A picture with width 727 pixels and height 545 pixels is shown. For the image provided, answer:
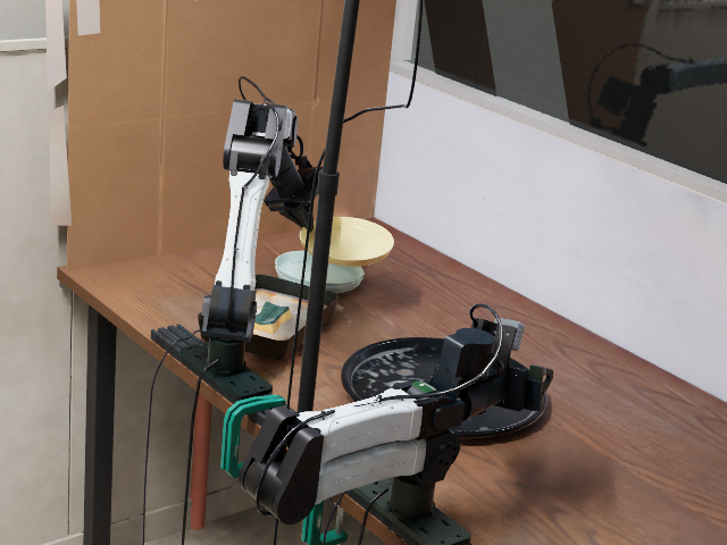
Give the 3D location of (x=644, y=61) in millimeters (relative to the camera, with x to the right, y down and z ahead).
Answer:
(526, -394, 2434)

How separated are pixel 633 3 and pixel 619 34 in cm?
6.5

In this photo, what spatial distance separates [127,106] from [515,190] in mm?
810

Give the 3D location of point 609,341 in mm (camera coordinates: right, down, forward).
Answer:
(486, 136, 2569)

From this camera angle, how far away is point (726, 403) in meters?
2.36

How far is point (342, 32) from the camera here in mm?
1812

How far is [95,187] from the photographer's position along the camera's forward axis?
2.60 meters

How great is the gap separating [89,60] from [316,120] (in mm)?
583

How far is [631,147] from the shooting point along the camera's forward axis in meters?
2.49

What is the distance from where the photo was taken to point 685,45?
2355mm

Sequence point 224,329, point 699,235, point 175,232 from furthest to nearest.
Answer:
point 175,232
point 699,235
point 224,329

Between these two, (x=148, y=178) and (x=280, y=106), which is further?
(x=148, y=178)

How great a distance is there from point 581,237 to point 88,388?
1.06 meters

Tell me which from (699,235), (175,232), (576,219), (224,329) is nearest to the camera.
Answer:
(224,329)

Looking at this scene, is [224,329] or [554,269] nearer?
[224,329]

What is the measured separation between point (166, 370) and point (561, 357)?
92.9 centimetres

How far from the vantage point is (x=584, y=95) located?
8.414 feet

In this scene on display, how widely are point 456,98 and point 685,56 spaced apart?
1.939 ft

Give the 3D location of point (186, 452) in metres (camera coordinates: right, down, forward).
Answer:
(-0.413, 0.420, 3.038)

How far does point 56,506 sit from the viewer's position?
285.8cm

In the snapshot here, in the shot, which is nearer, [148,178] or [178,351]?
[178,351]

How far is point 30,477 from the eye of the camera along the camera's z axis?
278.6cm

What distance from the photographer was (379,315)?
2.58 meters
